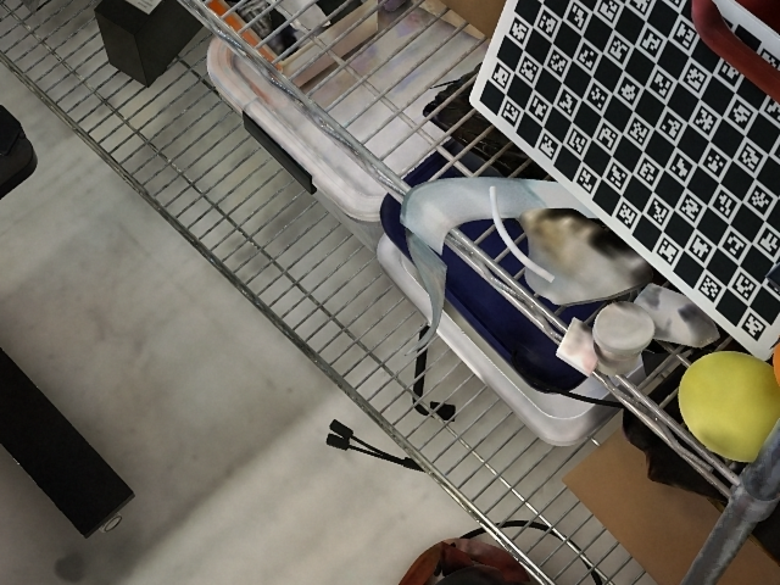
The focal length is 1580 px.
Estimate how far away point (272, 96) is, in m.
1.710
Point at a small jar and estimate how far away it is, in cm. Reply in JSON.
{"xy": [620, 327], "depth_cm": 108.7}
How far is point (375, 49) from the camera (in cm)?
173.6
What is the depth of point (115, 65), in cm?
192.0
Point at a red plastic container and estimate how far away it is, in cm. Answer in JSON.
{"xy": [756, 73], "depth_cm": 97.1}
